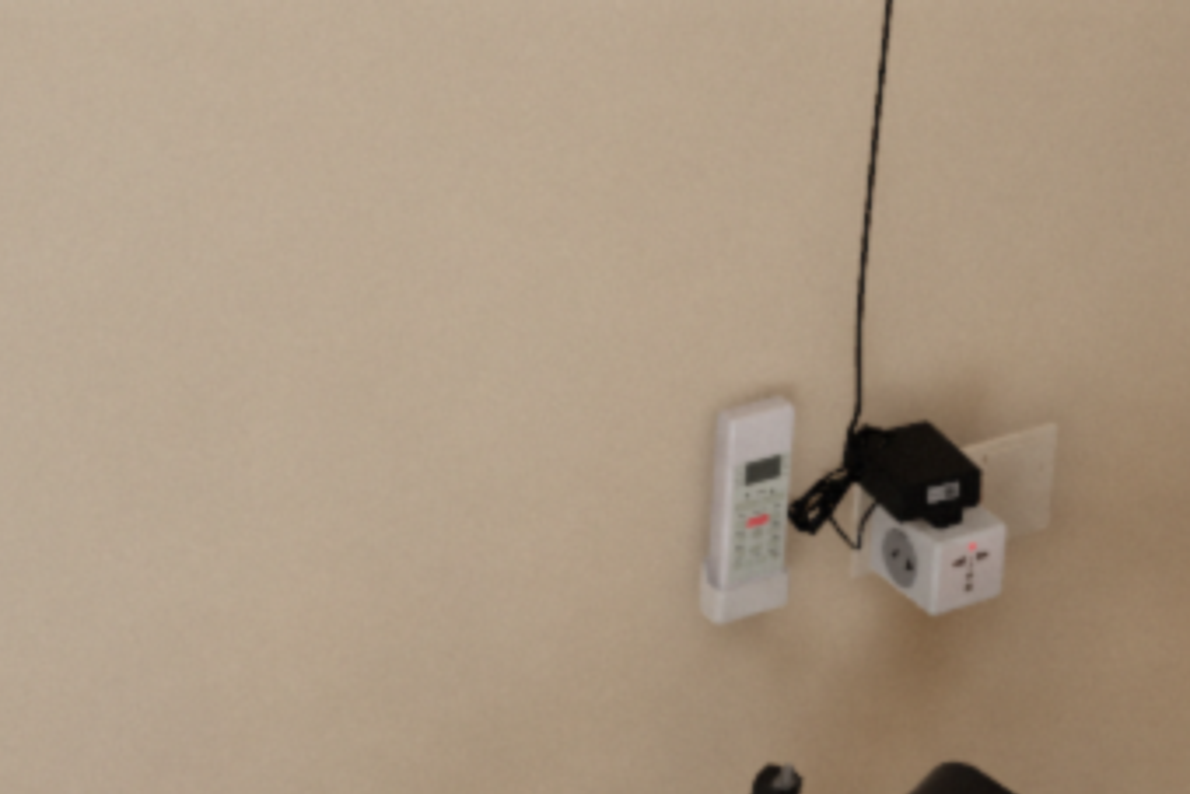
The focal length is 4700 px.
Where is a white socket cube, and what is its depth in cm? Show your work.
Location: (950, 575)
Edge pixels: (872, 562), (1004, 558)
Span in the image = sqrt((1004 - 872)**2 + (562 - 558)**2) = 132 px
Real span ~ 9.1 cm
Distance = focal length * real span / span in the image = 4700 * 9.1 / 132 = 324.0 cm
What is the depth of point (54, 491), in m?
2.76
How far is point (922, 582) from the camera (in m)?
3.10
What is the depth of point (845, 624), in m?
3.18
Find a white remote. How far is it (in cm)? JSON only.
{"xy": [761, 540], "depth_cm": 306.7}
